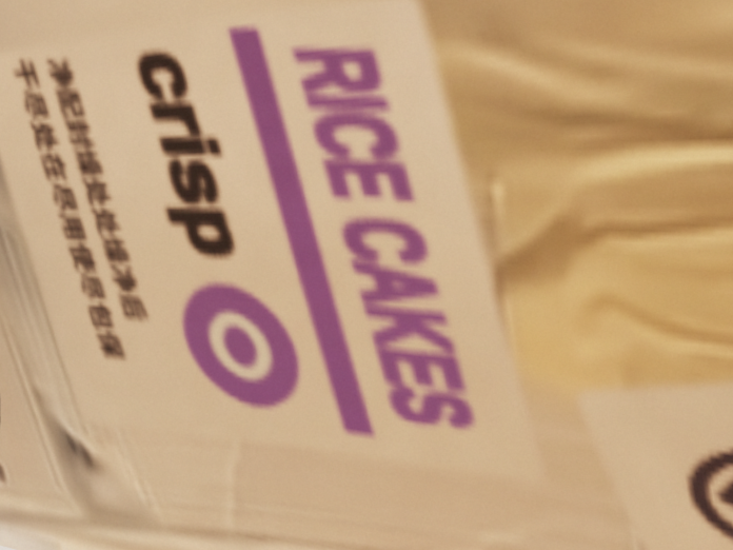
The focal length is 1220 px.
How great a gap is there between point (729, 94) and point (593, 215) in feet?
0.129

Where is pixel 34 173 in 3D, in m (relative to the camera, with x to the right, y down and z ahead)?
(-0.099, -0.030, 0.364)

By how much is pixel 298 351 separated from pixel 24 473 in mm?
152

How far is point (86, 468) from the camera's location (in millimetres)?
396

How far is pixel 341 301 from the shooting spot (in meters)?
0.300

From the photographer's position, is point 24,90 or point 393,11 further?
point 24,90

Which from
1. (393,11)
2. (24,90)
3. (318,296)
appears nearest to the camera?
(393,11)

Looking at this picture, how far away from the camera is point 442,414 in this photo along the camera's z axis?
0.956 feet

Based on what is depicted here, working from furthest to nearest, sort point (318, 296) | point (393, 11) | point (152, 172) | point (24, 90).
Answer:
1. point (24, 90)
2. point (152, 172)
3. point (318, 296)
4. point (393, 11)

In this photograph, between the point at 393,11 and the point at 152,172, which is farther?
the point at 152,172

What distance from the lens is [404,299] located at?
0.286 meters

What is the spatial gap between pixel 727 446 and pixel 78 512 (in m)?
0.237

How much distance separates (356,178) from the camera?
0.931ft

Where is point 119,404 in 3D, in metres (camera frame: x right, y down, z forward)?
(-0.075, 0.039, 0.373)

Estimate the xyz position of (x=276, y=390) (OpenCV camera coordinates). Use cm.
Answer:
(-2.4, 3.0, 32.7)

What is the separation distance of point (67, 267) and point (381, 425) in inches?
4.65

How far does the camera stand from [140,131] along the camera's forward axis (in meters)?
0.328

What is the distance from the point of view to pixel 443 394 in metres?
0.289

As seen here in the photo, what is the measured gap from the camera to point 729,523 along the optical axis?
0.823 ft

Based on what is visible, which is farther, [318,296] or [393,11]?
[318,296]

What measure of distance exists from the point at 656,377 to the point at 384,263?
0.070 metres

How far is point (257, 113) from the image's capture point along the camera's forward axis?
0.977 ft

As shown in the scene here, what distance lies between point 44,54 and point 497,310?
0.158 meters
